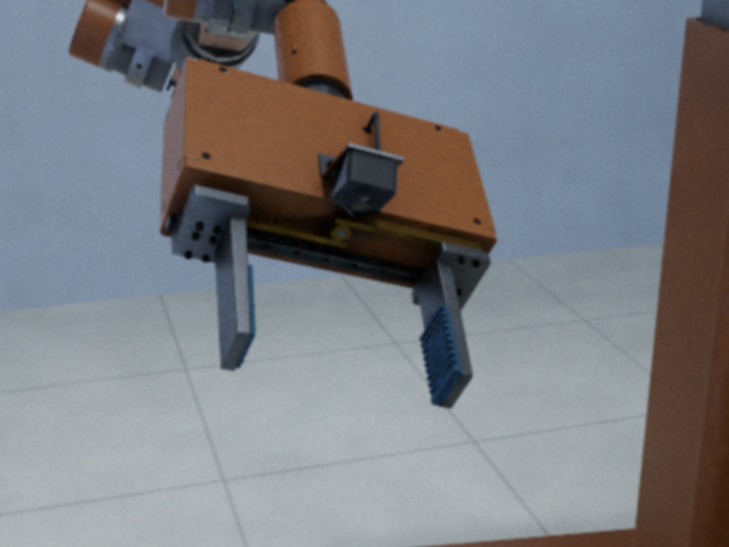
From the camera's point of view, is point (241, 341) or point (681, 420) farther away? point (681, 420)
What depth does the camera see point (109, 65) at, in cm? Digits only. 93.8
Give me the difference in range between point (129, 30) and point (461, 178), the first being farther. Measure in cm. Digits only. 35.2
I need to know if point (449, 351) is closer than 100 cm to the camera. Yes.
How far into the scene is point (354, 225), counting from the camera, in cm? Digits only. 51.4
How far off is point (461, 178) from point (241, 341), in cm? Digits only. 17.4
